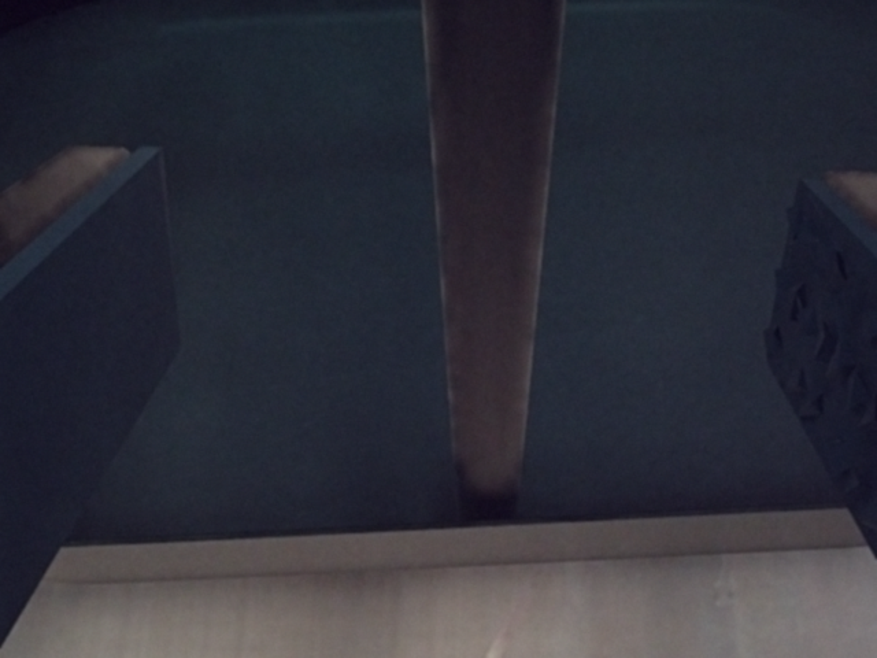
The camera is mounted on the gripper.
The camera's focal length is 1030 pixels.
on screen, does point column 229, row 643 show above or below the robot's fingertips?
below

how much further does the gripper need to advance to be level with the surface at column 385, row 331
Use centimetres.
about 11.0 cm

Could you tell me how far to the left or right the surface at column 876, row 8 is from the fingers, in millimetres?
101 mm to the right

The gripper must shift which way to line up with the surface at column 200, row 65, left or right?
left

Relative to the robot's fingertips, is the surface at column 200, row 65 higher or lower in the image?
higher

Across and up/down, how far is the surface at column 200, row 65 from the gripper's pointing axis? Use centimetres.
6.8 cm to the left; 1.4 cm down

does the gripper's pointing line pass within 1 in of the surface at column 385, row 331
nope

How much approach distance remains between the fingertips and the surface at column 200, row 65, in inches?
about 6.6 in

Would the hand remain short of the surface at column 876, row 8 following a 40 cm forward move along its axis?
nope

